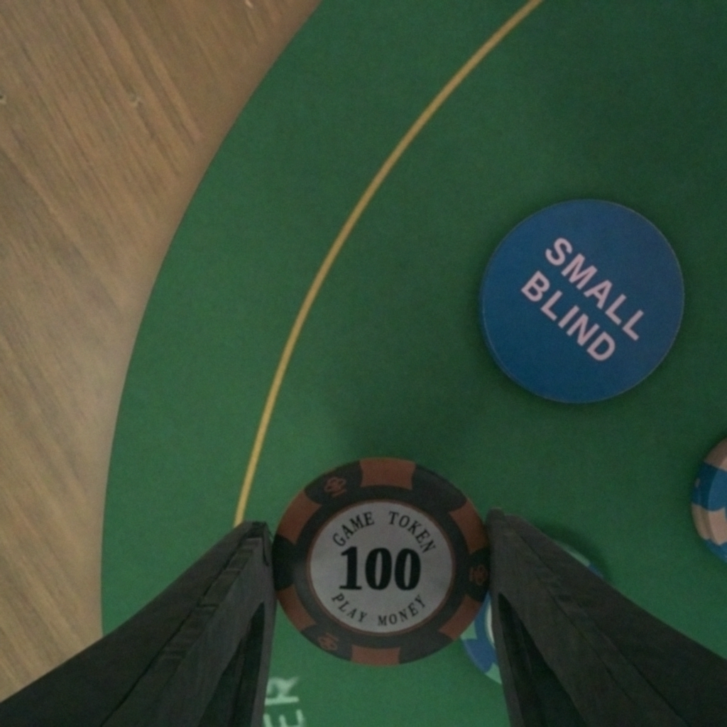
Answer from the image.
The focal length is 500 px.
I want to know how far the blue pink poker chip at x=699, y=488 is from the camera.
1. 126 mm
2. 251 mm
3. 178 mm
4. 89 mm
1
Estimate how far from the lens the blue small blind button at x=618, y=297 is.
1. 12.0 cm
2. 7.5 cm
1
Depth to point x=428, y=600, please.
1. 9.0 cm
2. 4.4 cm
1
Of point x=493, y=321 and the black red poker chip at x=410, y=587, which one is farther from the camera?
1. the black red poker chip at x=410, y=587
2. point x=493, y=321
2
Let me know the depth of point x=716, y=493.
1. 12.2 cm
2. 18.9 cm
1
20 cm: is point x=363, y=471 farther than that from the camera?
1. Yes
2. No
2
